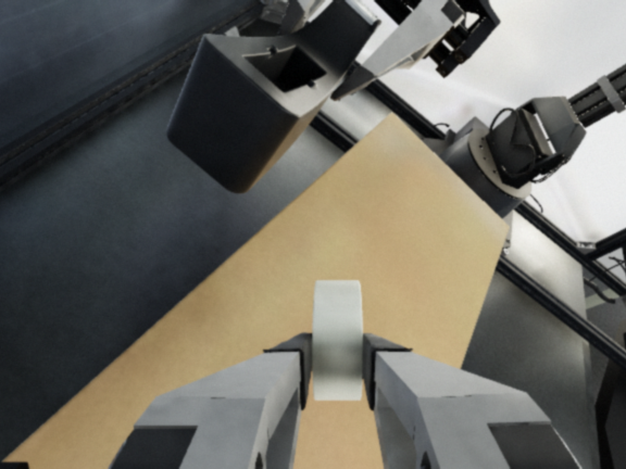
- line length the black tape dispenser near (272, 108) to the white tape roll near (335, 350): 108 mm
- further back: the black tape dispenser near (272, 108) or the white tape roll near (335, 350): The black tape dispenser
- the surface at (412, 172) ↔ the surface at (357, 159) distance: 69 mm
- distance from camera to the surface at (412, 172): 418 mm
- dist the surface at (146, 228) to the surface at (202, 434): 345 mm
